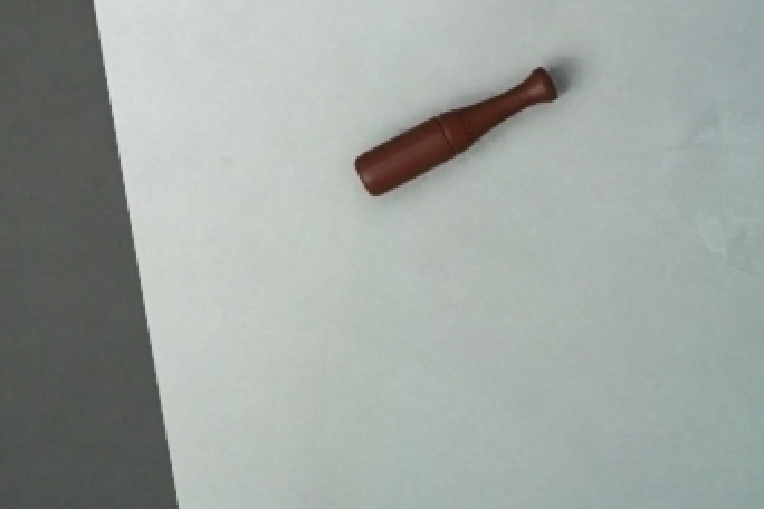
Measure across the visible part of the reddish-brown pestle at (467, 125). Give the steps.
Actual span ≈ 14.5 cm
Opposite edges: (359, 180), (555, 82)
Apparent span = √((555 − 359)² + (180 − 82)²) = 219 px
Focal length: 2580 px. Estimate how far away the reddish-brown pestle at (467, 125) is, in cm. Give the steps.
Distance = focal length × actual span ÷ apparent span = 2580 × 14.5 ÷ 219 = 170.8 cm
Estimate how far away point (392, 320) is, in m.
1.750
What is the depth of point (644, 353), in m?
1.711
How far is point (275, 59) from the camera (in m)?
1.779
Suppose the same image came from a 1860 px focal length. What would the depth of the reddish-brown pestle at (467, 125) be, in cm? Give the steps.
Distance = focal length × actual span ÷ apparent span = 1860 × 14.5 ÷ 219 = 123.2 cm
